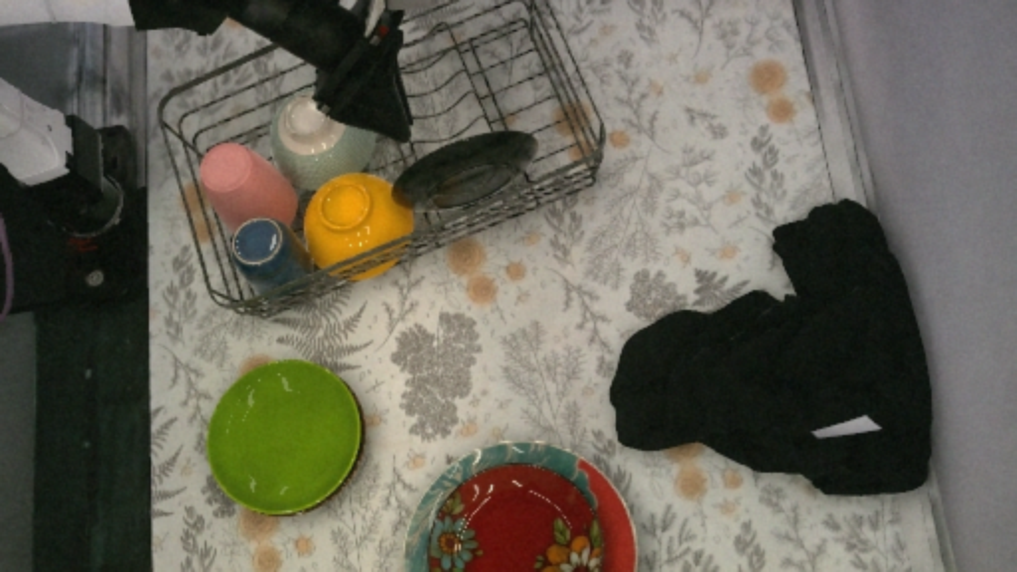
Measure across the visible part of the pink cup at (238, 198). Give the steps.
Real size ≈ 7.1 cm
Edge pixels: (220, 217), (272, 165)
Size in the image = √((272 - 220)² + (217 - 165)²) = 74 px
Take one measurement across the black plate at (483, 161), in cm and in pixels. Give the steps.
Real size ≈ 14.9 cm
Edge pixels: (393, 200), (537, 143)
Size in the image = √((537 - 393)² + (200 - 143)²) = 155 px
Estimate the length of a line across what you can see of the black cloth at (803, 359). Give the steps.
Real size ≈ 29.0 cm
Edge pixels: (610, 398), (921, 336)
Size in the image = √((921 - 610)² + (398 - 336)²) = 317 px
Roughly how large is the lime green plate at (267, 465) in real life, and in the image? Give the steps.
Real size ≈ 15.3 cm
Edge pixels: (226, 494), (341, 379)
Size in the image = √((341 - 226)² + (494 - 379)²) = 163 px
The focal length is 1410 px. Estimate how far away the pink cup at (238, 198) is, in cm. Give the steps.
Distance = focal length · real size / size in the image = 1410 · 7.1 / 74 = 135.3 cm
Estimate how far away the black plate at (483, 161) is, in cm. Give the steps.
Distance = focal length · real size / size in the image = 1410 · 14.9 / 155 = 135.5 cm
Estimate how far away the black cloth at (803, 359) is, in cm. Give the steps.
Distance = focal length · real size / size in the image = 1410 · 29.0 / 317 = 129.0 cm
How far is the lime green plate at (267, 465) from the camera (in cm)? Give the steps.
Distance = focal length · real size / size in the image = 1410 · 15.3 / 163 = 132.3 cm
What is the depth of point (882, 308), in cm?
122.3
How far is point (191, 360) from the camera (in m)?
1.425
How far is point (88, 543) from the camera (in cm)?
137.6
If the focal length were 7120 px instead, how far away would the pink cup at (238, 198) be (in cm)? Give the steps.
Distance = focal length · real size / size in the image = 7120 · 7.1 / 74 = 683.1 cm
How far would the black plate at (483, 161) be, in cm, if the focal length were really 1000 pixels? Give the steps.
Distance = focal length · real size / size in the image = 1000 · 14.9 / 155 = 96.1 cm
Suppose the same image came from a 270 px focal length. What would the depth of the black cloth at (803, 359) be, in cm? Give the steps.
Distance = focal length · real size / size in the image = 270 · 29.0 / 317 = 24.7 cm
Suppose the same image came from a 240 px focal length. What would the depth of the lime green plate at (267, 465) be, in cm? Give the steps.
Distance = focal length · real size / size in the image = 240 · 15.3 / 163 = 22.5 cm
